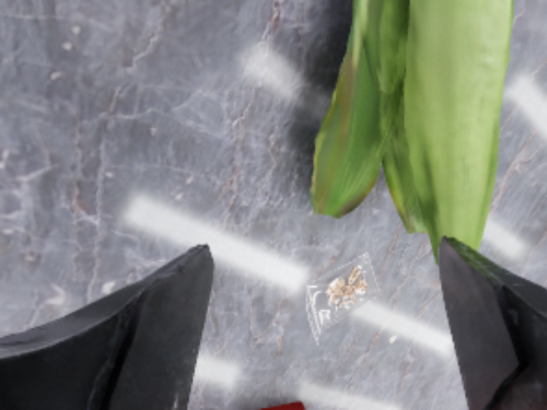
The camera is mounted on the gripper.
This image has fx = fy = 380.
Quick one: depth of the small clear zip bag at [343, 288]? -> Close to 24.4 cm.
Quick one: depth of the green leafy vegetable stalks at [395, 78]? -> Close to 18.1 cm.
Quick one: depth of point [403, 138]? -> Close to 19.1 cm.
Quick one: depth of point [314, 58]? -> Close to 20.1 cm.
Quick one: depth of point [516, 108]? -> Close to 23.9 cm.
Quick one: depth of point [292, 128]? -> Close to 21.0 cm.
